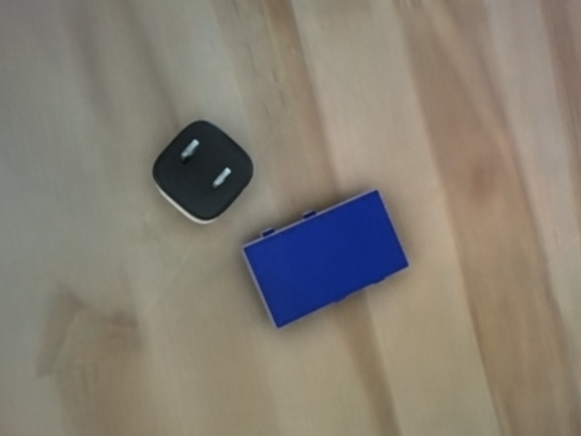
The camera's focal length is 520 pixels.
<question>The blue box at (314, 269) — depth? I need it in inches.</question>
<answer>The range from the camera to the blue box at (314, 269) is 7.8 inches.</answer>
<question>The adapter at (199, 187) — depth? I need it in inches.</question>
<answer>The range from the camera to the adapter at (199, 187) is 6.7 inches.</answer>
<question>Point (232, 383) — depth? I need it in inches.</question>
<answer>The range from the camera to point (232, 383) is 8.1 inches.</answer>
